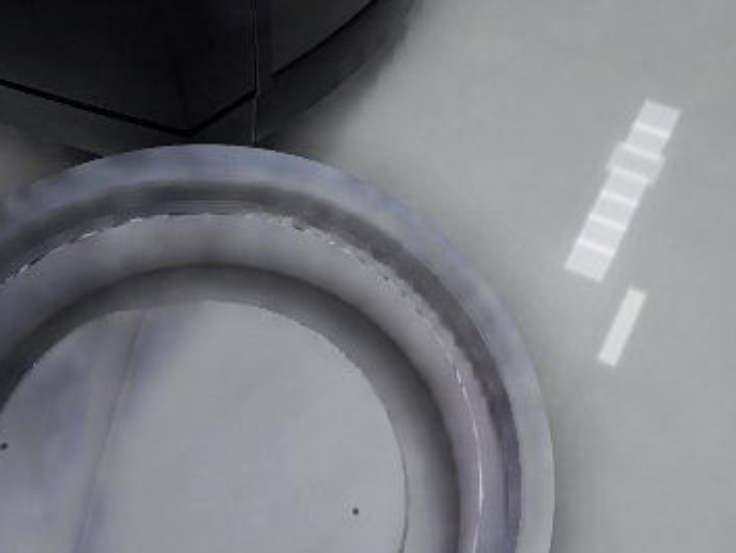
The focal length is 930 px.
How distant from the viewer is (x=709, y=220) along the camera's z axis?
0.494 feet

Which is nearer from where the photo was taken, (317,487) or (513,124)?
(317,487)

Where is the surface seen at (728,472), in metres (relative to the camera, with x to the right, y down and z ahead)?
(0.049, 0.027, 0.129)

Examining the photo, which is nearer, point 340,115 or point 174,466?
point 174,466

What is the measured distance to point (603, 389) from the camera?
5.33 inches

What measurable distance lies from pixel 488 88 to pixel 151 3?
0.221ft

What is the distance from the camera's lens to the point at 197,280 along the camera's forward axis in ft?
0.48

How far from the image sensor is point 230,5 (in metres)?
0.13

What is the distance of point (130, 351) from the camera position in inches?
5.37

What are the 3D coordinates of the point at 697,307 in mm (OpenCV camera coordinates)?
(49, 5, 142)

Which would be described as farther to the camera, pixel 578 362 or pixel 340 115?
pixel 340 115

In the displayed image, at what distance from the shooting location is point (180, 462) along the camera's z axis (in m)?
0.13

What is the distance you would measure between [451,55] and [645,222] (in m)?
0.05

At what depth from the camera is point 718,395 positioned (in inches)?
5.31

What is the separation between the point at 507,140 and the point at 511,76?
14 mm

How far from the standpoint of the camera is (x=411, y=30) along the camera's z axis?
0.17 meters

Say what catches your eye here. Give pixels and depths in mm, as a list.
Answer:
- white lid (159,478): 126 mm
